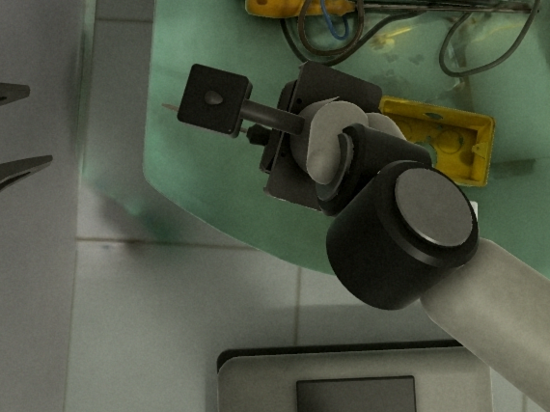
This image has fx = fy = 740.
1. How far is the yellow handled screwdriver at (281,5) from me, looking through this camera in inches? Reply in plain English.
The camera is separated from the yellow handled screwdriver at (281,5) by 27.6 inches.
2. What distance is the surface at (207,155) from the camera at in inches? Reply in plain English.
The depth of the surface at (207,155) is 28.2 inches.
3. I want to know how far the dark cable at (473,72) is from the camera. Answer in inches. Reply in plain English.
The depth at the dark cable at (473,72) is 26.4 inches.
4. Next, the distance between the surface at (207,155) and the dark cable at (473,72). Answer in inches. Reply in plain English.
Taking depth into account, the surface at (207,155) and the dark cable at (473,72) are 10.2 inches apart.
